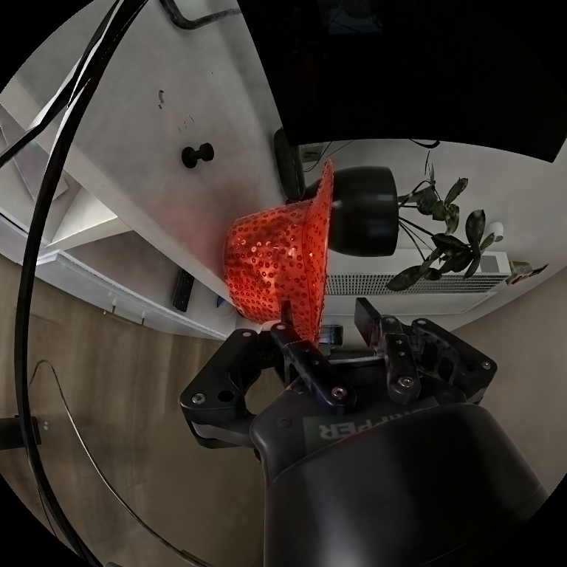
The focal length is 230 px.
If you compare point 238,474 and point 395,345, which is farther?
point 238,474

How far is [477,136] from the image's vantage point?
0.246 metres

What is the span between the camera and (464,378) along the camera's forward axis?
74 millimetres

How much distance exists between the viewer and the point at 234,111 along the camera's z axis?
23.8 cm

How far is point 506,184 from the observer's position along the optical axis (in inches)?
20.63

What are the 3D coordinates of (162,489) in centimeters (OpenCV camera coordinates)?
(-56.1, 95.5, 68.8)

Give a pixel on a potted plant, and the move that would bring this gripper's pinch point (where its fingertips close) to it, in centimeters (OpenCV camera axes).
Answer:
(368, 204), offset (13.8, -17.3, 25.1)

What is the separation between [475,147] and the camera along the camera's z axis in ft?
1.485

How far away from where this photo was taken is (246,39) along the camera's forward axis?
0.794 feet

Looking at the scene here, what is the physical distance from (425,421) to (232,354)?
81mm

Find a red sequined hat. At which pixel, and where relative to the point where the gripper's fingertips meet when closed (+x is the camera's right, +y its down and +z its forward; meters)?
(267,243), offset (-0.043, -0.053, 0.021)

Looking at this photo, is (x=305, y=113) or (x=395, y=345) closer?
(x=395, y=345)

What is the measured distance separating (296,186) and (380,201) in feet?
0.550

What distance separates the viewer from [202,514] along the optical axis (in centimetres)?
88.8

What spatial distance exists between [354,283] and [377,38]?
3.719 ft

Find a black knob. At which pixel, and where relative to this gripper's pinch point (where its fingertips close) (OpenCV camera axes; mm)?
(187, 157), offset (-108, -122, -9)

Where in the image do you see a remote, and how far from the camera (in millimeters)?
[187, 286], 446 millimeters

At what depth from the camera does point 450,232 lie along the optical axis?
398 millimetres

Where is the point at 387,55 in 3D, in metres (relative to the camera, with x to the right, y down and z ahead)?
(0.134, -0.292, 0.177)

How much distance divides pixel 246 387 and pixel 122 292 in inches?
13.15
